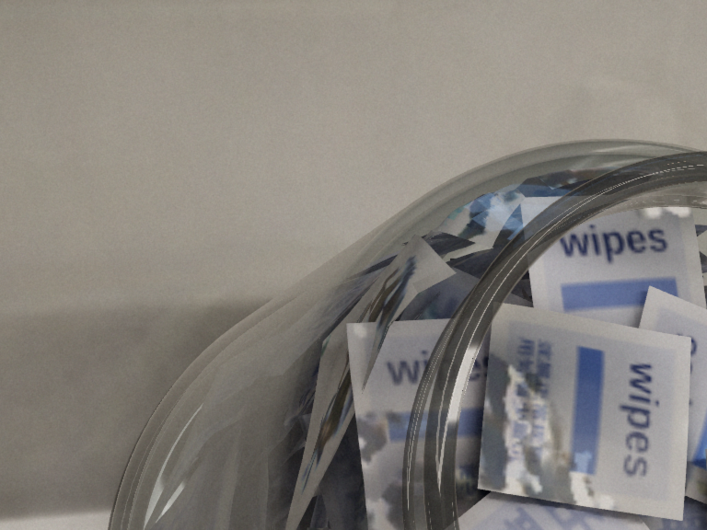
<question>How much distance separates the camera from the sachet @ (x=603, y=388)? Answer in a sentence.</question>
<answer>The camera is 72.8cm from the sachet @ (x=603, y=388).</answer>
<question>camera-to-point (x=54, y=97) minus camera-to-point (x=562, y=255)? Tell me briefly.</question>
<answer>by 16.1cm</answer>
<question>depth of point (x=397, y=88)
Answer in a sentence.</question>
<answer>The camera is 95.0cm from point (x=397, y=88).</answer>
